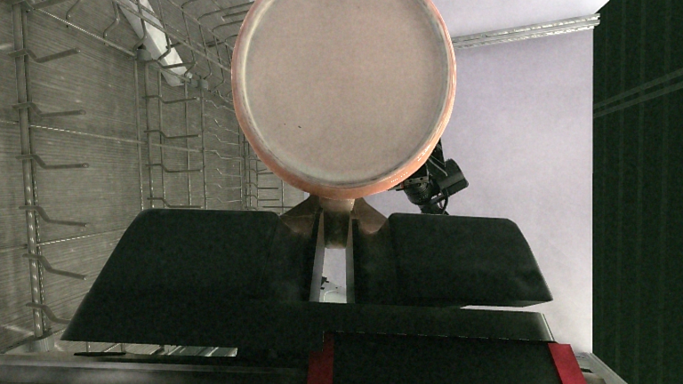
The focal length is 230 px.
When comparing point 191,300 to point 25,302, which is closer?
point 191,300

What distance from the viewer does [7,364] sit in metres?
0.029

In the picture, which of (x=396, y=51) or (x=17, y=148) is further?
(x=17, y=148)

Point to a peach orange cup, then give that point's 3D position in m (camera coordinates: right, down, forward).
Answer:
(337,68), at (-0.001, -0.042, 0.076)

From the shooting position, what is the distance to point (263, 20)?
2.87 inches

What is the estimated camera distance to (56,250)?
0.795 feet

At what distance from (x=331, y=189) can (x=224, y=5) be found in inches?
24.03

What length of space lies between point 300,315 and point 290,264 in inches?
0.85

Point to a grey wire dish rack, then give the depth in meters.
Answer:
(26, 124), 0.197 meters

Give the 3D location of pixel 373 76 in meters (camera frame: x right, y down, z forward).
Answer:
(0.011, -0.039, 0.076)

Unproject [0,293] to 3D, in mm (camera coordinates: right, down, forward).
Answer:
(-315, 94, 208)

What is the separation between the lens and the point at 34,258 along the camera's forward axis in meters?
0.193

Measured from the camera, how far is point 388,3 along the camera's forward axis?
0.072 m

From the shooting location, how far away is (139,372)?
0.029 metres

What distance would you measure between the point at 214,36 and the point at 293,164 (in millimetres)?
467

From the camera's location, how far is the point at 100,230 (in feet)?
0.910

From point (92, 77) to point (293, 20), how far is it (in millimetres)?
357

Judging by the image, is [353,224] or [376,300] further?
[353,224]

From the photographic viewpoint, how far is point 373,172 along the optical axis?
81 mm
